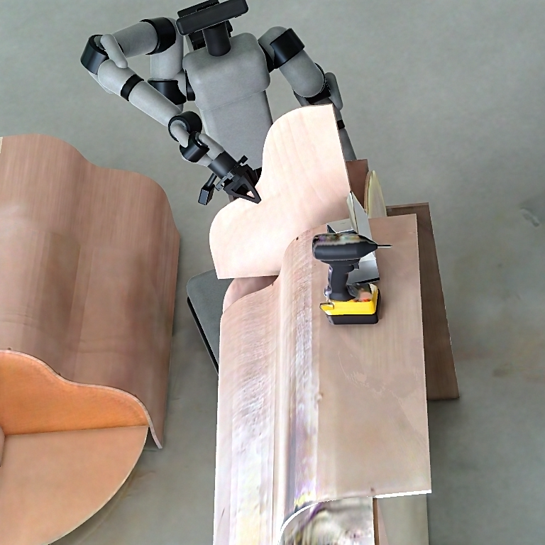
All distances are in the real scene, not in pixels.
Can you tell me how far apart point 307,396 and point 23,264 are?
159.3cm

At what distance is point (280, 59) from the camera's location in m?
4.824

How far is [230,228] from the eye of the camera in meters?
4.583

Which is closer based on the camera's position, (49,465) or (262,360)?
(262,360)

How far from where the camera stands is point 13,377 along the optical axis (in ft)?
17.442

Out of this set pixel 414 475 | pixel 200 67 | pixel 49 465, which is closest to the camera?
pixel 414 475

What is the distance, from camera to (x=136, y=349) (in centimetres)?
546.5

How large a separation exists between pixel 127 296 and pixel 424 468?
6.109ft

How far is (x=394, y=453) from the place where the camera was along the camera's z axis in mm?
3904

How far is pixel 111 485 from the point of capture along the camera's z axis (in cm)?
535.4

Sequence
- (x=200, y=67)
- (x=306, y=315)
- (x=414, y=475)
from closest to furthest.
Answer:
1. (x=414, y=475)
2. (x=306, y=315)
3. (x=200, y=67)

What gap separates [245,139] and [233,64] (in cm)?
27.8

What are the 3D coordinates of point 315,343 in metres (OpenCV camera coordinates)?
(0.092, 0.152, 4.136)

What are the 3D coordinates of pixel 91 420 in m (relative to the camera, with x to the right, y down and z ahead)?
(-0.511, 0.417, 5.460)

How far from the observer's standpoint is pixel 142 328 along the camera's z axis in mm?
5527

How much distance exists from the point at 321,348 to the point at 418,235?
0.945 meters

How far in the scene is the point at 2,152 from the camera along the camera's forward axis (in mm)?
5719

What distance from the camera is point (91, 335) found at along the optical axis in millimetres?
5440

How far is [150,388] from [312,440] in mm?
1567

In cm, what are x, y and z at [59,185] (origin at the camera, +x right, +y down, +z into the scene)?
(-62.1, -25.4, 565.7)

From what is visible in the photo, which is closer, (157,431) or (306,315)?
(306,315)

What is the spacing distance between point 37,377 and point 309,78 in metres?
1.174
